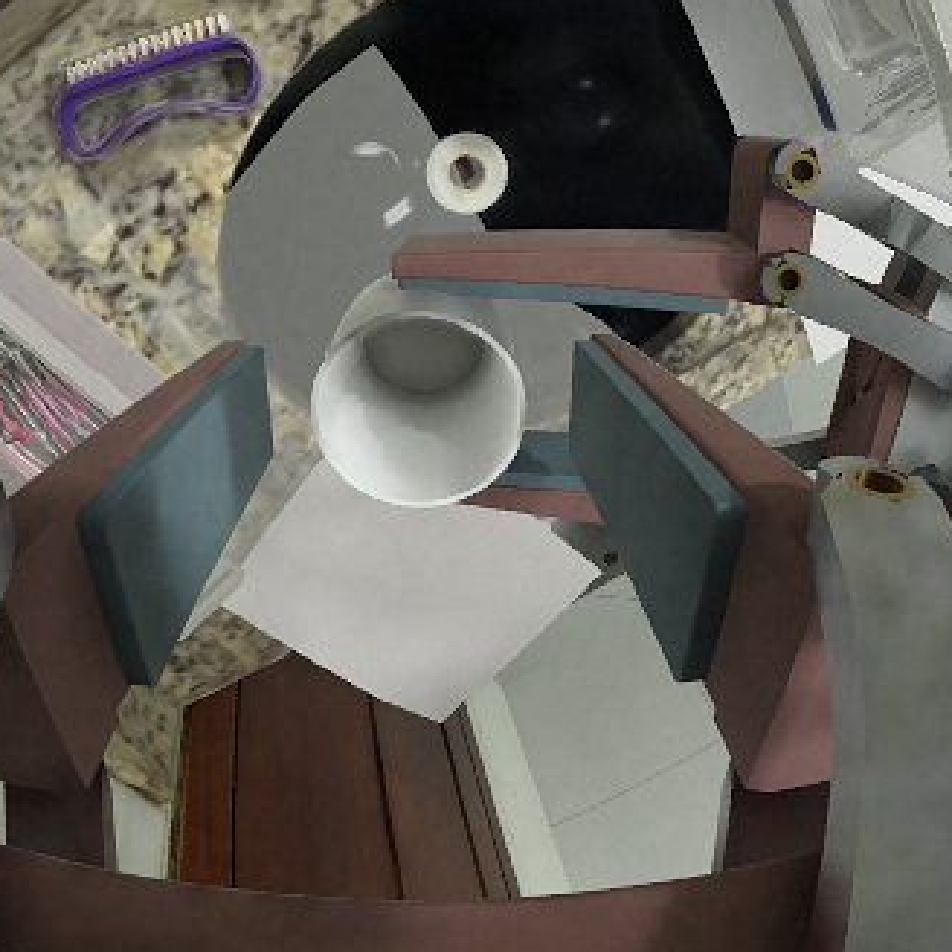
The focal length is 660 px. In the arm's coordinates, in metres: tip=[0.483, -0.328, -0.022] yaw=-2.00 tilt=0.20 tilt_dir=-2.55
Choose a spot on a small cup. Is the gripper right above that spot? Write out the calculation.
Small cup: at (416, 361)
Spot straight below the gripper: (389, 320)
Gap right in the image ≈ 0.005 m
Gap up in the image ≈ -0.010 m
Image right, in the arm's axes = (cos(yaw), sin(yaw)) = (cos(-2.00), sin(-2.00)) = (-0.416, -0.909)
Image up, in the arm's axes = (-sin(yaw), cos(yaw)) = (0.909, -0.416)
Move = gap right × image right + gap up × image up = 0.005 × (-0.416, -0.909) + (-0.010) × (0.909, -0.416) = (-0.011, 0.000) m
Goal = tip + move = (0.483, -0.328) + (-0.011, 0.000) = (0.472, -0.328) m
Distance to move = √((-0.011)² + 0.000²) = 0.011 m
Lined up (within 0.02 m)? 0.011 < 0.02, so yes
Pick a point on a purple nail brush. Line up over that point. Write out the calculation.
Purple nail brush: at (137, 59)
Spot straight below the gripper: (389, 320)
Gap right in the image ≈ -0.095 m
Gap up in the image ≈ 0.087 m
Image right, in the arm's axes = (cos(yaw), sin(yaw)) = (cos(-2.00), sin(-2.00)) = (-0.416, -0.909)
Image up, in the arm's axes = (-sin(yaw), cos(yaw)) = (0.909, -0.416)
Move = gap right × image right + gap up × image up = -0.095 × (-0.416, -0.909) + 0.087 × (0.909, -0.416) = (0.119, 0.050) m
Goal = tip + move = (0.483, -0.328) + (0.119, 0.050) = (0.602, -0.278) m
Distance to move = √(0.119² + 0.050²) = 0.129 m
Lined up before the move (within 0.02 m)? 0.129 ≥ 0.02, so no
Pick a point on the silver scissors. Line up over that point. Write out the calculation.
Silver scissors: at (74, 425)
Spot straight below the gripper: (389, 320)
Gap right in the image ≈ -0.160 m
Gap up in the image ≈ -0.099 m
Image right, in the arm's axes = (cos(yaw), sin(yaw)) = (cos(-2.00), sin(-2.00)) = (-0.416, -0.909)
Image up, in the arm's axes = (-sin(yaw), cos(yaw)) = (0.909, -0.416)
Move = gap right × image right + gap up × image up = -0.160 × (-0.416, -0.909) + (-0.099) × (0.909, -0.416) = (-0.023, 0.187) m
Goal = tip + move = (0.483, -0.328) + (-0.023, 0.187) = (0.460, -0.141) m
Distance to move = √((-0.023)² + 0.187²) = 0.188 m
Lined up before the move (within 0.02 m)? 0.188 ≥ 0.02, so no
